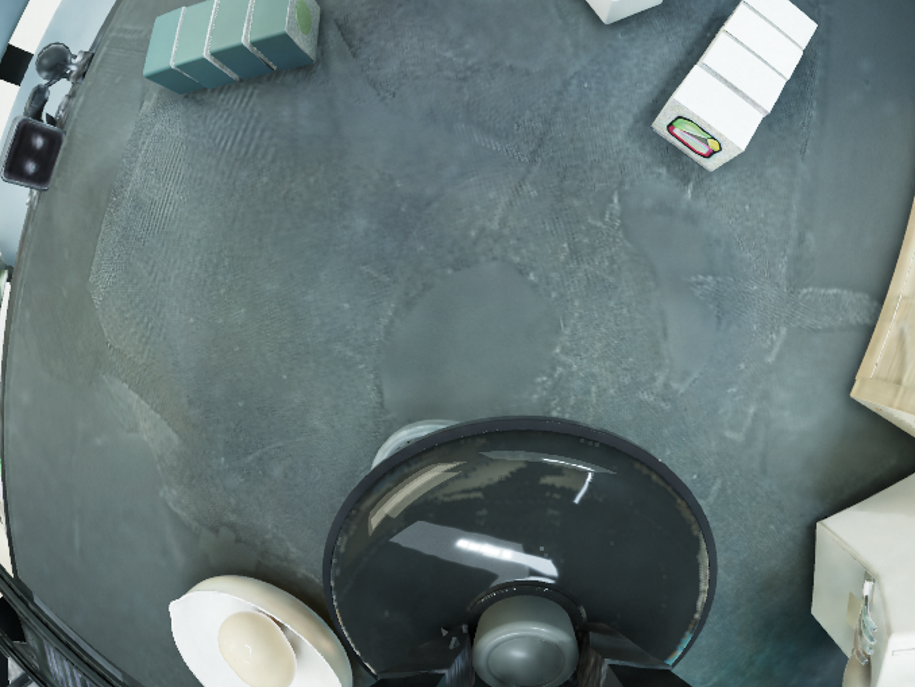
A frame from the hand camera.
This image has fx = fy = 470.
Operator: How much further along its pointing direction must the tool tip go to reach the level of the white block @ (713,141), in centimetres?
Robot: 5 centimetres
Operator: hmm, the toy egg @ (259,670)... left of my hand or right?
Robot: left
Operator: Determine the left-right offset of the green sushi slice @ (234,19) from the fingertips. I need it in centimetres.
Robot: 13 centimetres left
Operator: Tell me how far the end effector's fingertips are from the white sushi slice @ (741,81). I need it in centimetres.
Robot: 22 centimetres
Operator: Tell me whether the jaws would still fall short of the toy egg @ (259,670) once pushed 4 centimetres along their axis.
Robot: yes
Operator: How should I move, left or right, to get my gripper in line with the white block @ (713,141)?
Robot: right
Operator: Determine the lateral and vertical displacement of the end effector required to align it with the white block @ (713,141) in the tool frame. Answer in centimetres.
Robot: 8 centimetres right, 17 centimetres up
